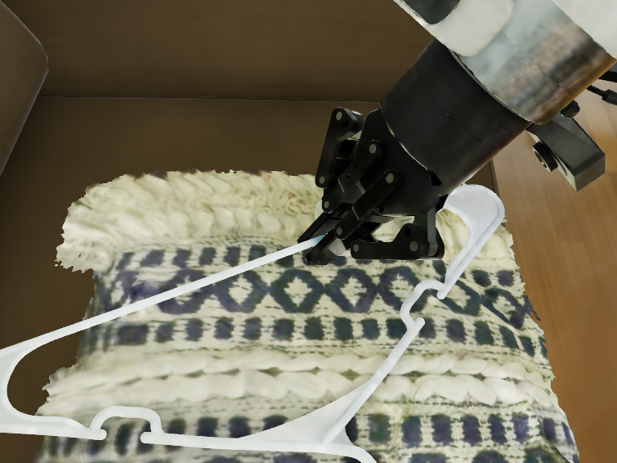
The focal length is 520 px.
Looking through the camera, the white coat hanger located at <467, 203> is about 413 mm away.
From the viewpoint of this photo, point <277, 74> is 774 mm away.
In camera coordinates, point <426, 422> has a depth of 346 mm.
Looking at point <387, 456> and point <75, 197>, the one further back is point <75, 197>.
